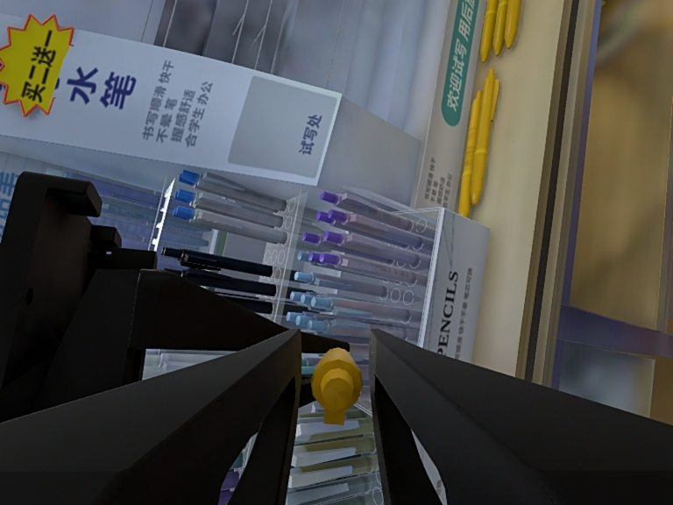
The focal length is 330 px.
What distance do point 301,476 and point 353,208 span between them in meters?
0.200

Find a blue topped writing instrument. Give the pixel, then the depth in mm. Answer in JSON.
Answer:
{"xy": [197, 215], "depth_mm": 252}

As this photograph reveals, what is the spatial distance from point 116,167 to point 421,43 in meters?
0.336

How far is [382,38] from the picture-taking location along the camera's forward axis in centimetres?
38.9

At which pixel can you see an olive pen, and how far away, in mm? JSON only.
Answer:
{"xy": [351, 446], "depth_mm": 264}

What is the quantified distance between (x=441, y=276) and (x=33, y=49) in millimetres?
366

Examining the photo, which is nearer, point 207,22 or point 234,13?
point 234,13

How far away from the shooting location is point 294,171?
0.868 feet

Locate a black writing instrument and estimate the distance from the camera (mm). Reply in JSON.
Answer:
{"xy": [190, 275], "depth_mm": 249}

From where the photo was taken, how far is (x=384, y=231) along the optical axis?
0.840 feet

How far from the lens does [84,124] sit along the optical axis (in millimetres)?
258

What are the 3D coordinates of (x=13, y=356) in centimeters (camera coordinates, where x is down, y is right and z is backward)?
(2.3, -7.1, -7.2)

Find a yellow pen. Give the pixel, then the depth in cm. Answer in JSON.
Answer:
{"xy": [329, 380], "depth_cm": 6.4}

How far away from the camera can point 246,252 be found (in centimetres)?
32.9

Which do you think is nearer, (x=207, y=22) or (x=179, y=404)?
(x=179, y=404)

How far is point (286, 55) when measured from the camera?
0.325m

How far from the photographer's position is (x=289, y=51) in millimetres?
326

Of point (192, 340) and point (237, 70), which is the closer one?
point (192, 340)

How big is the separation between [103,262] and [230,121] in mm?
181

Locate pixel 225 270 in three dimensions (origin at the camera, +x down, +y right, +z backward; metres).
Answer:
(0.017, -0.107, -0.318)

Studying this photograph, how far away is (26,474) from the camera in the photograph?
2.1 cm
